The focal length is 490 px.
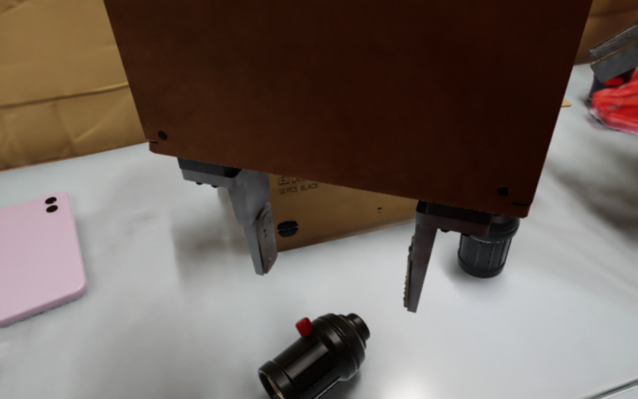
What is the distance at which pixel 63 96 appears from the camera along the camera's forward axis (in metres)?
0.492

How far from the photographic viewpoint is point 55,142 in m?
0.507

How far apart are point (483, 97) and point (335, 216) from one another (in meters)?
0.236

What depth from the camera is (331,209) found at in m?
0.370

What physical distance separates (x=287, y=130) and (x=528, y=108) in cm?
8.2

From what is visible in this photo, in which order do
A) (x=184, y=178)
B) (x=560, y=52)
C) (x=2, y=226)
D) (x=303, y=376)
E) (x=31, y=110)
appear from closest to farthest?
(x=560, y=52)
(x=184, y=178)
(x=303, y=376)
(x=2, y=226)
(x=31, y=110)

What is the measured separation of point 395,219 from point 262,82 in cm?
24.7

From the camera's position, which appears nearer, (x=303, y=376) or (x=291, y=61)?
(x=291, y=61)

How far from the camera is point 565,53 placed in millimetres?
132

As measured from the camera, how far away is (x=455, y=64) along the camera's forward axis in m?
0.144

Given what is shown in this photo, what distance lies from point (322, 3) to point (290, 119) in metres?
0.044

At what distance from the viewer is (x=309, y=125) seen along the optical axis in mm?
175

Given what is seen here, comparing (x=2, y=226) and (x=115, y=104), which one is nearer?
(x=2, y=226)

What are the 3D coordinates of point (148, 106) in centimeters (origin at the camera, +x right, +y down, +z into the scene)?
(-6.9, -3.7, 19.6)

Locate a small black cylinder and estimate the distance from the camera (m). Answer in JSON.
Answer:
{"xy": [328, 357], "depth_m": 0.274}

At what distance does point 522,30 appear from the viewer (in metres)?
0.132

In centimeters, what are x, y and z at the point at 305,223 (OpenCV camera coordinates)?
(-1.1, 1.8, 37.3)

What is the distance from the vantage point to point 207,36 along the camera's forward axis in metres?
0.167
